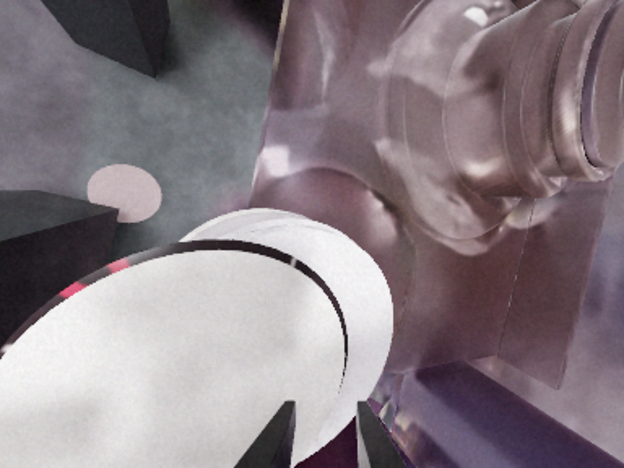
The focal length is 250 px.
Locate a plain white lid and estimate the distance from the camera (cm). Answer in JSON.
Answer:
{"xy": [359, 296], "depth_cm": 14.8}

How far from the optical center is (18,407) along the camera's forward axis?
0.310 ft

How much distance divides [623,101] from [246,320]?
0.868ft

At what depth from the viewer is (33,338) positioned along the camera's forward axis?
0.305ft

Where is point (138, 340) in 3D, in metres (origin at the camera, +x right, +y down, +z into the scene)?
(-0.063, 0.040, 0.104)

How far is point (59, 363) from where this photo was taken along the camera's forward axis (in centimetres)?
9.6

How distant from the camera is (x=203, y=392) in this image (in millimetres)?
116

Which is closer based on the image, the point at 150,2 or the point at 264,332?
the point at 264,332

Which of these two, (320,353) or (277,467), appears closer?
(277,467)

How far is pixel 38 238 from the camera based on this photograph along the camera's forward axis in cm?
32.8

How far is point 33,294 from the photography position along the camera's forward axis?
35.5 centimetres

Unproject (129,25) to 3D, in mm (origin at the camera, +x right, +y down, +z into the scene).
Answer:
(-287, -340, 453)

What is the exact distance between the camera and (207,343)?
0.114m

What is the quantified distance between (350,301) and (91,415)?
11.4 cm

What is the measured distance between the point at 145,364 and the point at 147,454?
0.128ft

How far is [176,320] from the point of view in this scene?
0.353 ft

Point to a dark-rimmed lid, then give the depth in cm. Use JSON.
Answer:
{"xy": [23, 329], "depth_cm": 9.4}

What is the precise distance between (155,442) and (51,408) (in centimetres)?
3.8

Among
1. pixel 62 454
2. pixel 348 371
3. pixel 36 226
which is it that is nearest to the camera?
pixel 62 454
